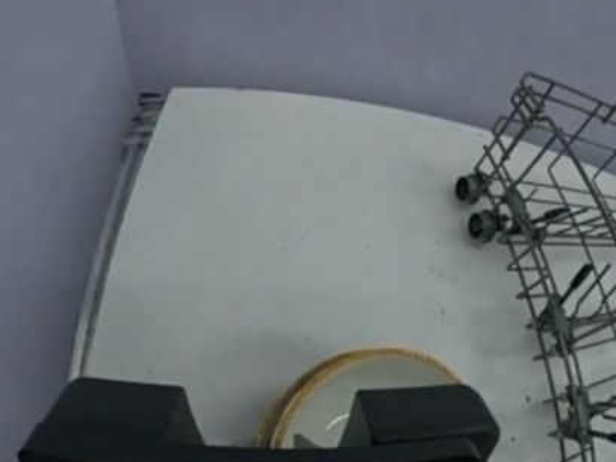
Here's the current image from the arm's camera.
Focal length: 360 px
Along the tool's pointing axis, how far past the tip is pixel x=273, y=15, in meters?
0.316 m
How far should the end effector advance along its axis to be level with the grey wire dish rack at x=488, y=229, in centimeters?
20.5 cm
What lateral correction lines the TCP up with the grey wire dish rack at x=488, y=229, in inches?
right 8.2 in
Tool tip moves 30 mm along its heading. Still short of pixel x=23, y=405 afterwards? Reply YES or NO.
YES
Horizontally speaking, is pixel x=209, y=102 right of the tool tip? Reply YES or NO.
NO
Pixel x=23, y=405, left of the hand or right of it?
left
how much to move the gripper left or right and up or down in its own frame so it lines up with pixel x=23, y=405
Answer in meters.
left 0.205 m, down 0.058 m
